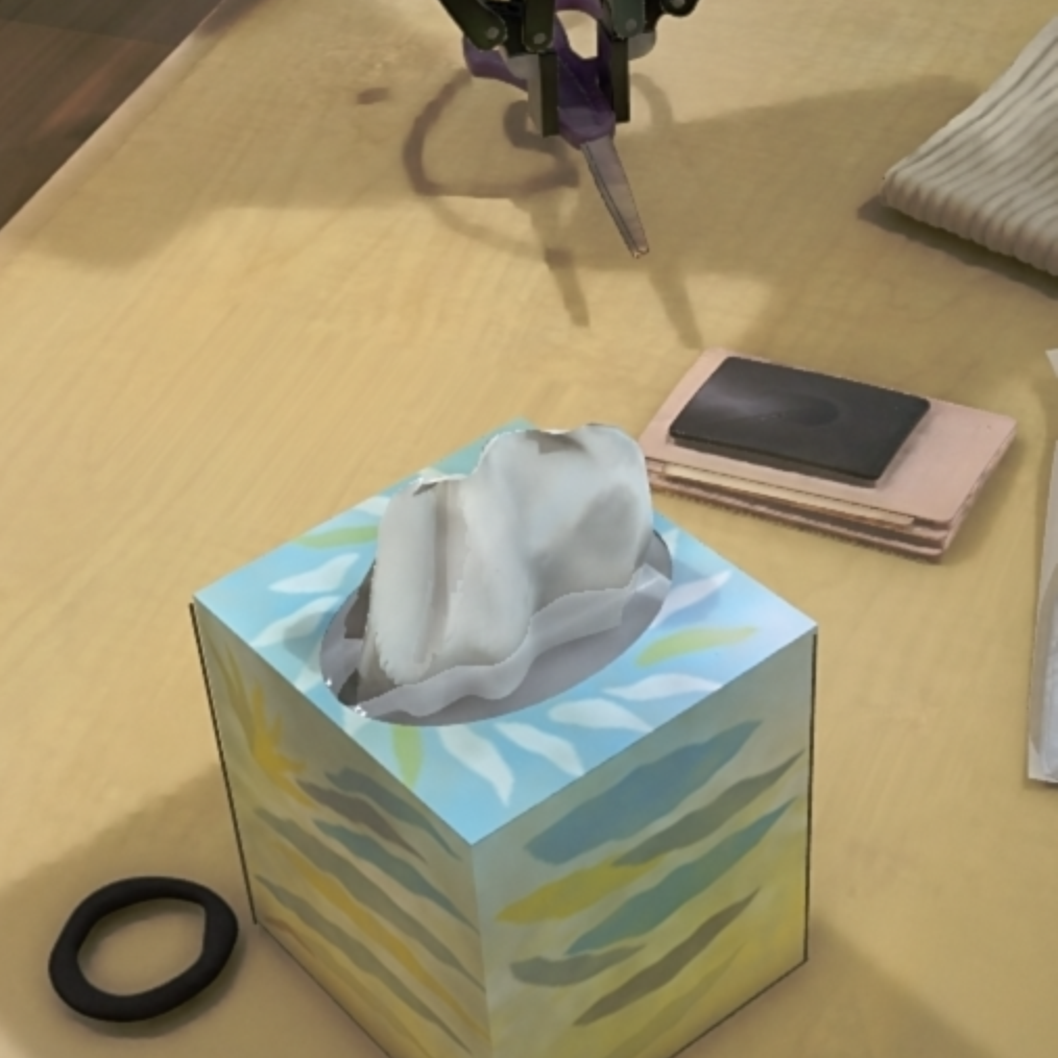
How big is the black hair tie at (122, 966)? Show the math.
True size ≈ 5.4 cm
Opposite edges: (77, 1012), (204, 885)
Size in pixels = √((204 − 77)² + (1012 − 885)²) = 180 px
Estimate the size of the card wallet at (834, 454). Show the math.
True size ≈ 11.3 cm
Opposite edges: (659, 411), (980, 491)
Size in pixels = √((980 − 659)² + (491 − 411)²) = 331 px
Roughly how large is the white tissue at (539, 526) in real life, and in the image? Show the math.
True size ≈ 8.4 cm
Opposite edges: (344, 632), (646, 469)
Size in pixels = √((646 − 344)² + (632 − 469)²) = 343 px
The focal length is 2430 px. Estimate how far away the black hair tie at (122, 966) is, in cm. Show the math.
Depth = focal length × true size ÷ size in pixels = 2430 × 5.4 ÷ 180 = 72.9 cm
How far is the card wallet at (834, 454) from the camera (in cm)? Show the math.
Depth = focal length × true size ÷ size in pixels = 2430 × 11.3 ÷ 331 = 83.0 cm
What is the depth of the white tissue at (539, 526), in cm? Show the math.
Depth = focal length × true size ÷ size in pixels = 2430 × 8.4 ÷ 343 = 59.5 cm
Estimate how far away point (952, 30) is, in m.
1.035
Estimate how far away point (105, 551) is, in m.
0.835
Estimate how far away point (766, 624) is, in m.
0.588
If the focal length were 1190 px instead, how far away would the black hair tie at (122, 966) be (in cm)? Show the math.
Depth = focal length × true size ÷ size in pixels = 1190 × 5.4 ÷ 180 = 35.7 cm
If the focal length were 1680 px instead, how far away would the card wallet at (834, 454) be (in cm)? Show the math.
Depth = focal length × true size ÷ size in pixels = 1680 × 11.3 ÷ 331 = 57.4 cm
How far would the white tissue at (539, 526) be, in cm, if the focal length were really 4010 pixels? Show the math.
Depth = focal length × true size ÷ size in pixels = 4010 × 8.4 ÷ 343 = 98.2 cm
